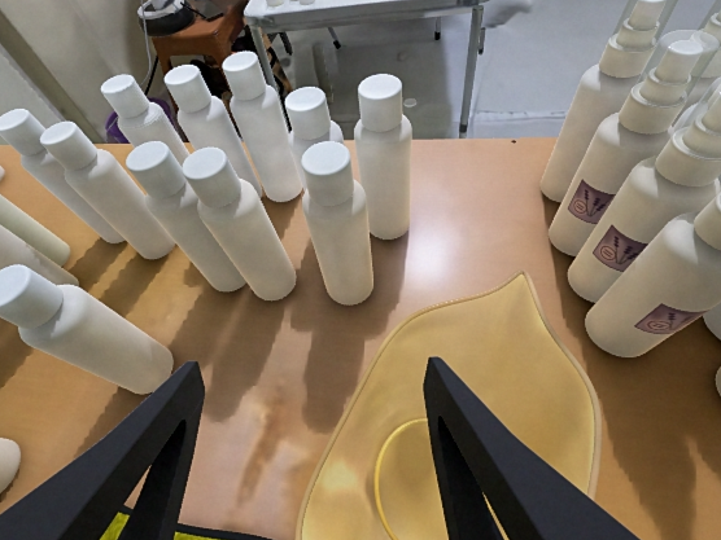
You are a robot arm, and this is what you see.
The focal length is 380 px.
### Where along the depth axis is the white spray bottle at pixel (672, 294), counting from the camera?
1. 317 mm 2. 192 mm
2

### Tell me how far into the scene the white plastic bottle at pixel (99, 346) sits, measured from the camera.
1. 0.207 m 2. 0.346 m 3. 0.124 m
1

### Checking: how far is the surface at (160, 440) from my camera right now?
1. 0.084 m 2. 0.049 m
1

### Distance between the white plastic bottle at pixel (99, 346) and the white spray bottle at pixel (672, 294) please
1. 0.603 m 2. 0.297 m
2

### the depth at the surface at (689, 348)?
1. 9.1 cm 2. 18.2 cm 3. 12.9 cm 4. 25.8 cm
4

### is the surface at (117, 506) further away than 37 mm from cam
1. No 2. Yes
2

